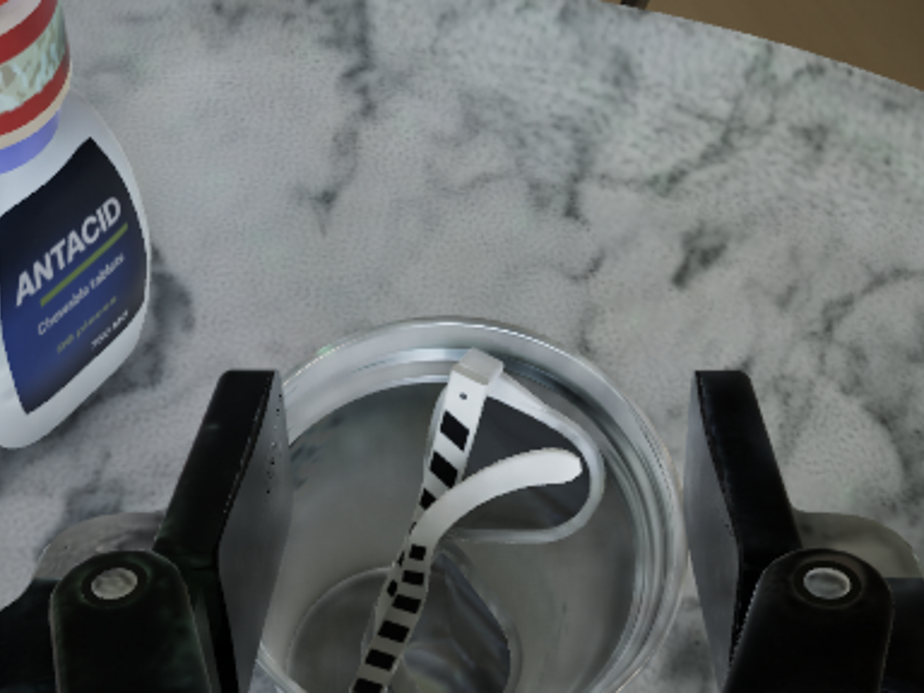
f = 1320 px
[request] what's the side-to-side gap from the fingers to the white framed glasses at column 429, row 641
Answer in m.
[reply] left 0.020 metres
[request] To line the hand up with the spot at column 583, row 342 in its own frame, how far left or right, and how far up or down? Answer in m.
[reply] right 0.025 metres / down 0.125 metres
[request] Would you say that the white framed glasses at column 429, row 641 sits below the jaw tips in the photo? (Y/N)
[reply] Y
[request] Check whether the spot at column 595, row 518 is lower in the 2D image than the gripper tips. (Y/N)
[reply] Y
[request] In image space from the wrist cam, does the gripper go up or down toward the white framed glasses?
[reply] down
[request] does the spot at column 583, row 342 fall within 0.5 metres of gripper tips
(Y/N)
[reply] Y
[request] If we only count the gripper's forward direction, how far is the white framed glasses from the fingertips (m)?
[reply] about 0.126 metres
